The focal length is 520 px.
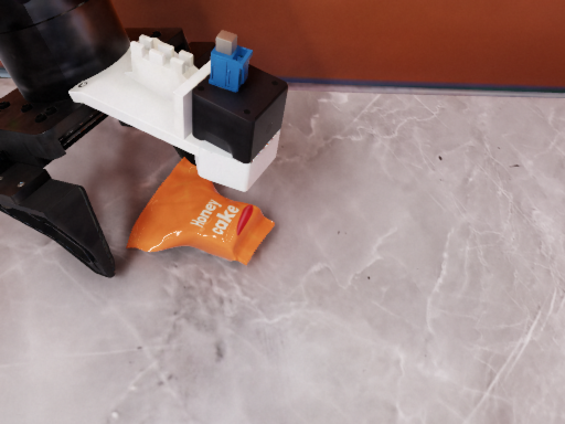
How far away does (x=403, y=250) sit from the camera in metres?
0.359

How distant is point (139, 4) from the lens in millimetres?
401

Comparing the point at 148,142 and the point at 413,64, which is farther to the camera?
the point at 413,64

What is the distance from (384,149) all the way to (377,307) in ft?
0.442

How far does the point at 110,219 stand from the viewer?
33.2 cm

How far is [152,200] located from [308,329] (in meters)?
0.126

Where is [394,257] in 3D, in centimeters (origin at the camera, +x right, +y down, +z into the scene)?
(7.6, 3.1, 35.4)

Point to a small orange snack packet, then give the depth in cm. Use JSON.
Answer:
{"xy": [184, 207], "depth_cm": 32.5}

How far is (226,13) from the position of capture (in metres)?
0.418

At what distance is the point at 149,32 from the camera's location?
28.8 cm

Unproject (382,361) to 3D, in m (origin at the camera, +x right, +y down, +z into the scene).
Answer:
(0.059, 0.089, 0.312)

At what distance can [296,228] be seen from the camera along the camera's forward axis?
353mm

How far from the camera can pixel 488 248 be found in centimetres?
37.2

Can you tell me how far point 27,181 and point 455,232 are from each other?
277mm

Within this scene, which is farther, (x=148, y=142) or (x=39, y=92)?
(x=148, y=142)

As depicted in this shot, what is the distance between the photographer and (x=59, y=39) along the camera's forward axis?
22.8 cm

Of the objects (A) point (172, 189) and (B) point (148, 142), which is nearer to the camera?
(A) point (172, 189)

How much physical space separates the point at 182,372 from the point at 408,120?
0.269 meters
